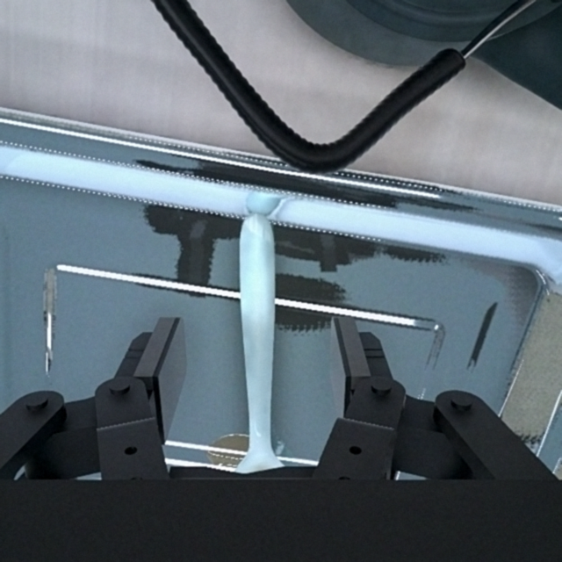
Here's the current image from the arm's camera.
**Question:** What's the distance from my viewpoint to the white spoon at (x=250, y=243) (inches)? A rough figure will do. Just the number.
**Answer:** 8

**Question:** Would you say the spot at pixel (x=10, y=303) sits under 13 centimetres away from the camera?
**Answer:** no

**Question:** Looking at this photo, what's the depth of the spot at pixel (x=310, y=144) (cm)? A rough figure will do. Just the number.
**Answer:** 12

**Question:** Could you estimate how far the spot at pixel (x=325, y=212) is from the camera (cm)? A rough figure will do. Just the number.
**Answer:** 19

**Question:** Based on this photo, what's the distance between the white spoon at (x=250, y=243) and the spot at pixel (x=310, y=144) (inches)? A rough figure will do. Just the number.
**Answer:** 3

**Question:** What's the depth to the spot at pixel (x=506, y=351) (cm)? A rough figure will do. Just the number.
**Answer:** 22

